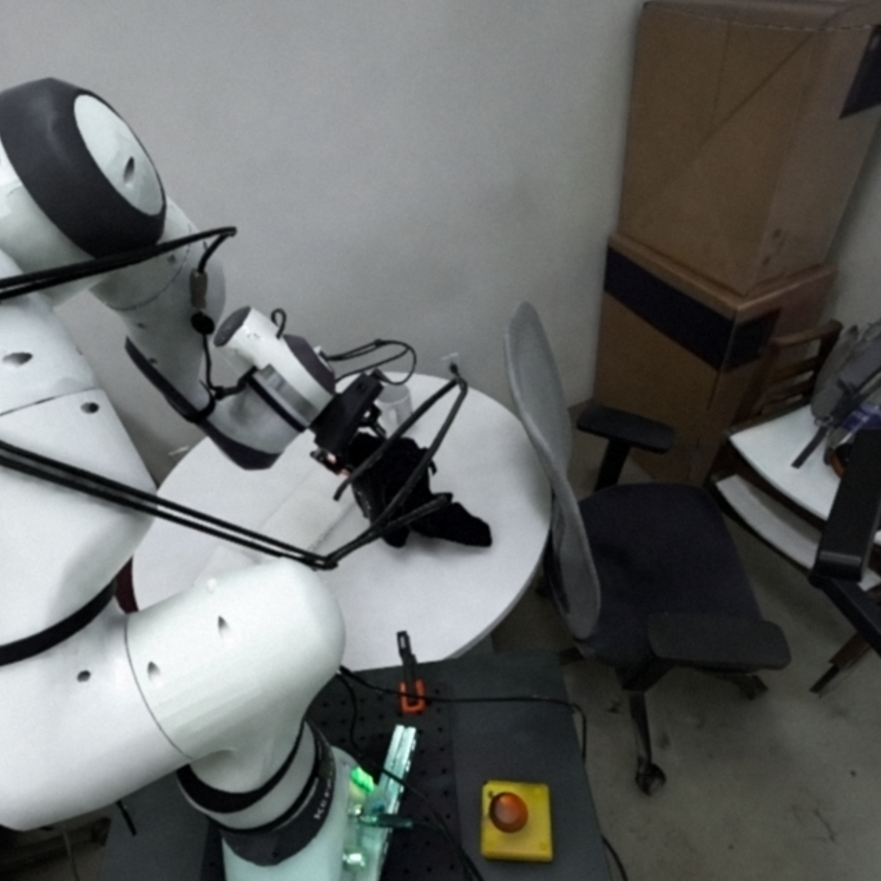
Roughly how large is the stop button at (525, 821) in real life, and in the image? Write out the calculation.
Actual size ≈ 7.3 cm
Endpoints: (481, 820), (550, 823)
Apparent size = √((550 − 481)² + (823 − 820)²) = 69 px
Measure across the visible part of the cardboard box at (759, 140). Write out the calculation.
Actual size ≈ 56.7 cm
Endpoints: (627, 127), (867, 151)
Apparent size = √((867 − 627)² + (151 − 127)²) = 241 px
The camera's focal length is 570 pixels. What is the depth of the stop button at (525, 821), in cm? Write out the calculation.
Depth = focal length × actual size / apparent size = 570 × 7.3 / 69 = 60.3 cm
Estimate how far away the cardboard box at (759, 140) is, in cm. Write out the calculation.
Depth = focal length × actual size / apparent size = 570 × 56.7 / 241 = 134.1 cm
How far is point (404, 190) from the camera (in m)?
1.515
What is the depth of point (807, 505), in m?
1.246
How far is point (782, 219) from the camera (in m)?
1.324
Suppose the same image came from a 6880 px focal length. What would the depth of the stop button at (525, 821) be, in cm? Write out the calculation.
Depth = focal length × actual size / apparent size = 6880 × 7.3 / 69 = 727.9 cm
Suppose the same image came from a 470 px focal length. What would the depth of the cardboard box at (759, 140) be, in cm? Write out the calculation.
Depth = focal length × actual size / apparent size = 470 × 56.7 / 241 = 110.6 cm
